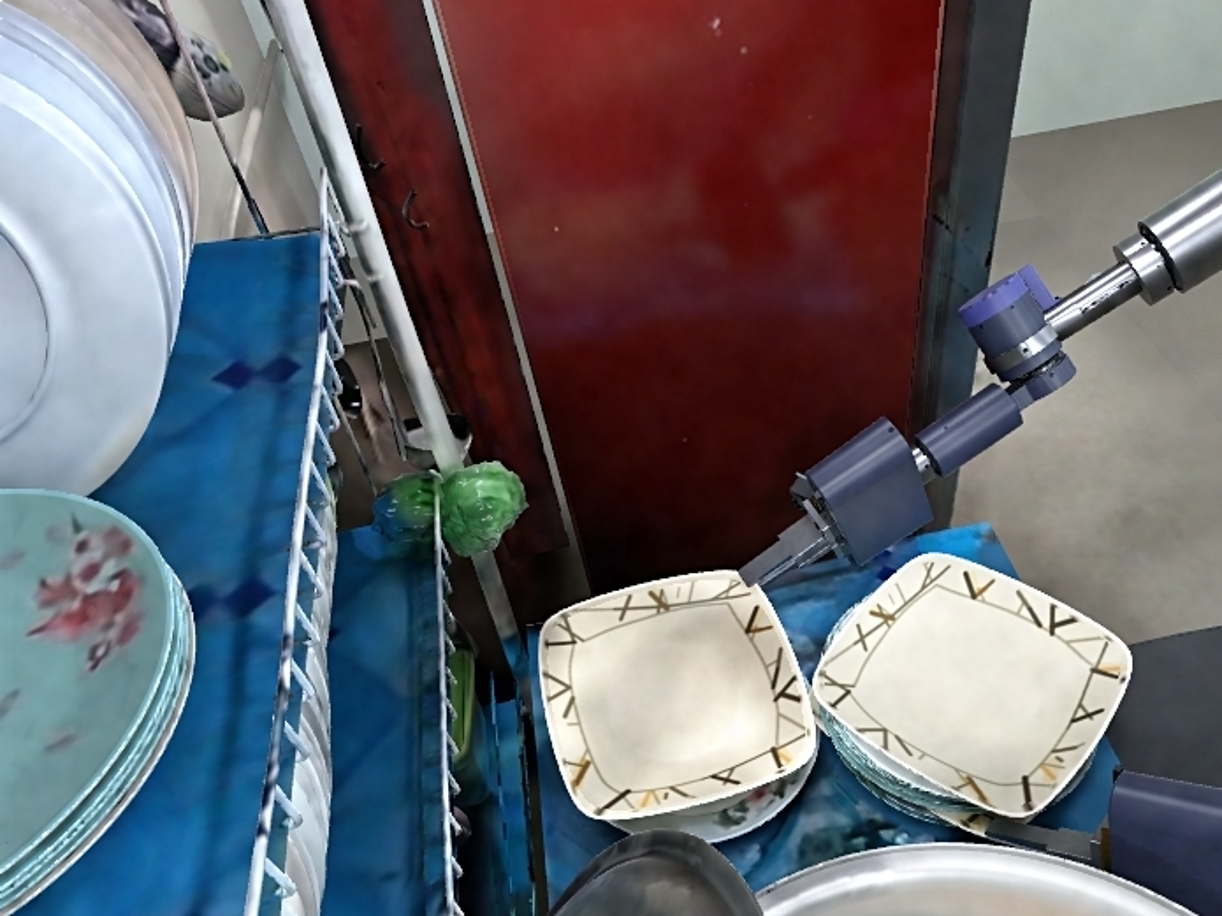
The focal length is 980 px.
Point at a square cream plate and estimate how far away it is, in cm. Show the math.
Location: (663, 721)
Edge pixels: (546, 725), (797, 662)
Apparent span = sqrt((797 - 546)^2 + (725 - 662)^2) = 259 px
Real span ≈ 22.1 cm
Depth = focal length * real span / apparent span = 980 * 22.1 / 259 = 83.6 cm
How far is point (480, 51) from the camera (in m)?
0.826
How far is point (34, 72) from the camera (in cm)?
47.7
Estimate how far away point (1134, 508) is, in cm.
172.0
